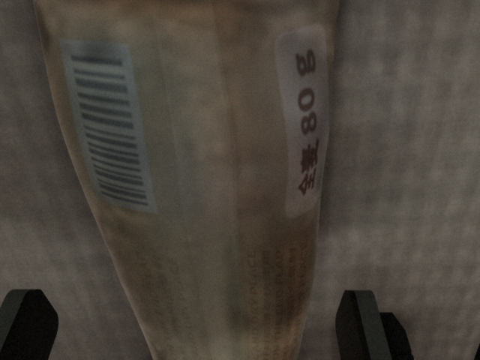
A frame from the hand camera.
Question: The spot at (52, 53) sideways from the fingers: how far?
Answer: left 2.8 centimeters

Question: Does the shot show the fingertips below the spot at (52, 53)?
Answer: yes

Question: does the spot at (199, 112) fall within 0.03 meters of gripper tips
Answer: no

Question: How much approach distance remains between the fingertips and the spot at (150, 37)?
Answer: 1.6 centimeters

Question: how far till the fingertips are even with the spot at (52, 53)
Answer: 1.8 centimeters

